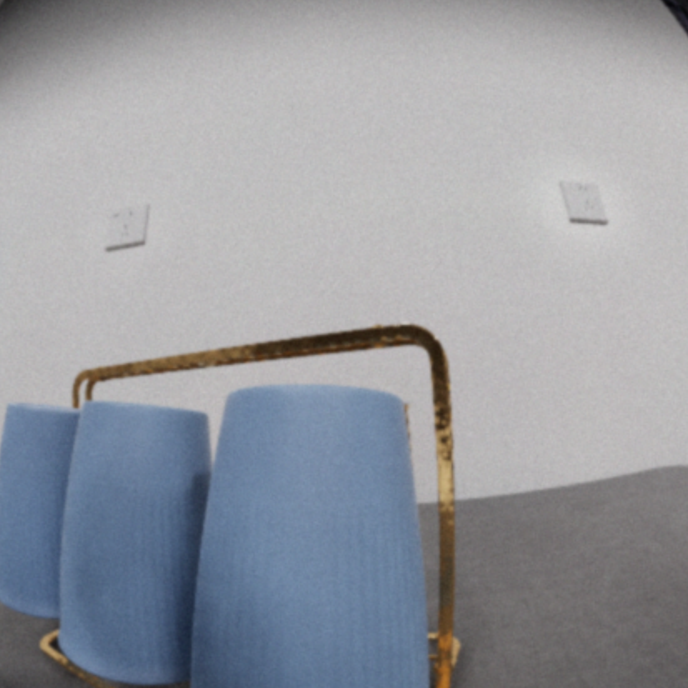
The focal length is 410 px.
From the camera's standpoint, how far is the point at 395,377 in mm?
631

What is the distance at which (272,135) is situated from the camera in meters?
0.718

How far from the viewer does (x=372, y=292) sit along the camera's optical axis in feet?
2.151

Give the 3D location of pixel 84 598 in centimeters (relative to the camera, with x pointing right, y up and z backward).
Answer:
(-9.5, -9.3, -11.0)

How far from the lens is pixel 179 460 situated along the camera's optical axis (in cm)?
14.1

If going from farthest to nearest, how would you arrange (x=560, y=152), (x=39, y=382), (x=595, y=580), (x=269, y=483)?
(x=560, y=152)
(x=39, y=382)
(x=595, y=580)
(x=269, y=483)

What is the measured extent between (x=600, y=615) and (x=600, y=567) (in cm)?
8.7

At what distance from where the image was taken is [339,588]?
0.086 metres

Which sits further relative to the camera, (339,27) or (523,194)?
(339,27)

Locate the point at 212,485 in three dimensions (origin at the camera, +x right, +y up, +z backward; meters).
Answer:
(-0.037, -0.040, -0.109)

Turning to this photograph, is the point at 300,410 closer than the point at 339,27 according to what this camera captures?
Yes

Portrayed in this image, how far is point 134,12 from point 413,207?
106.8 centimetres

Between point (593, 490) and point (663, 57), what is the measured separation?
1.247 metres

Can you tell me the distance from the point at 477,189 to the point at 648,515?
1.914 ft

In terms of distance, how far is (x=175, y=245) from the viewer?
2.248 ft

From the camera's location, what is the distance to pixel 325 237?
2.215 feet

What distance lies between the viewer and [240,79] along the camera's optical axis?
0.752m
